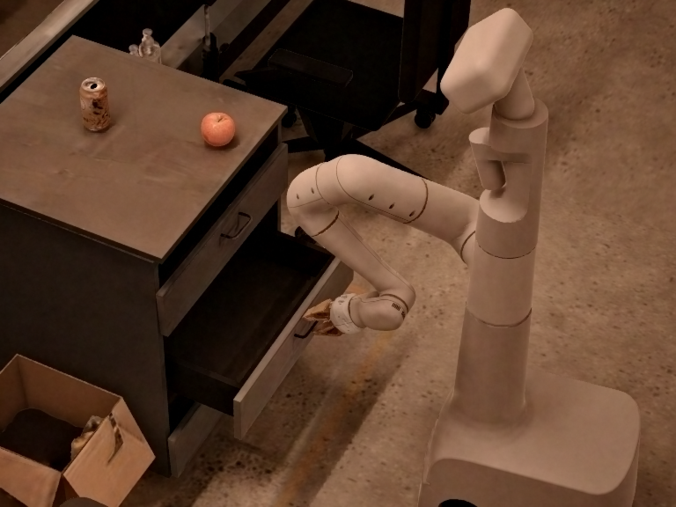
Question: What's the z-distance of the apple @ <218, 129> from the camera?
(A) 656 cm
(B) 210 cm
(C) 371 cm
Answer: (C) 371 cm

Question: What's the depth of pixel <154, 96> in this frame?
(A) 769 cm
(B) 1519 cm
(C) 389 cm
(D) 3003 cm
Answer: (C) 389 cm

Question: Quick one: depth of pixel <524, 504>?
(A) 197 cm
(B) 388 cm
Answer: (B) 388 cm

